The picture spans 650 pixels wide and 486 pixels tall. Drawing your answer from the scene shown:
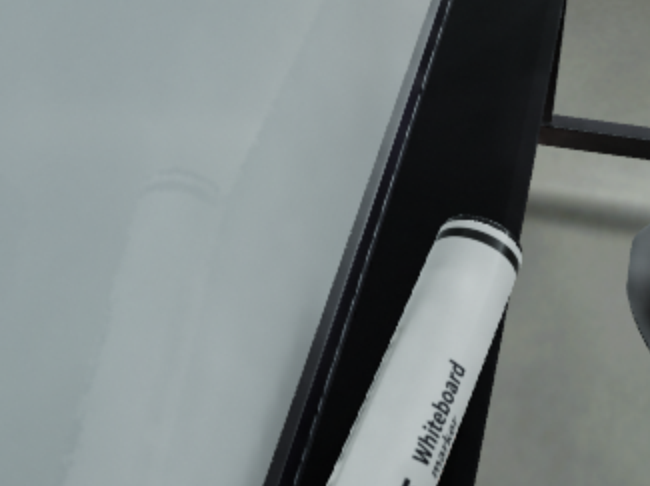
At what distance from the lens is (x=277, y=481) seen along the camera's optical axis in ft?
0.538

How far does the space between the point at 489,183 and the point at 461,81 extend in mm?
40

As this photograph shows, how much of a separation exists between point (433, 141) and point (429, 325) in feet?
0.291

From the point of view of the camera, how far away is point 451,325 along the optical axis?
0.150 meters

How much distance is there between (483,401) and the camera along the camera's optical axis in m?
0.177

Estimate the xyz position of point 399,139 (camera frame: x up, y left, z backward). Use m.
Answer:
(0.024, -0.017, -0.218)

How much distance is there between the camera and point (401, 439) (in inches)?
5.54

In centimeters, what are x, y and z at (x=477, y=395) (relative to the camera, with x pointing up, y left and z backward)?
(-2.9, -2.9, -17.8)

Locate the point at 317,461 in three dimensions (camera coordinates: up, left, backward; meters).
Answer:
(-0.041, 0.001, -0.180)

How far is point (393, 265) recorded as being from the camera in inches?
8.14

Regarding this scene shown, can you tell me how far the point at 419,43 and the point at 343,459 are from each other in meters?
0.126

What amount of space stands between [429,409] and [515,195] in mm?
80

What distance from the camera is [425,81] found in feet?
0.780

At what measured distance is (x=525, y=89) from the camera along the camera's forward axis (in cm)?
23.2

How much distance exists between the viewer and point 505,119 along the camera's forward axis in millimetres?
227

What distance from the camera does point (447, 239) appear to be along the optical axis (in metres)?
0.161
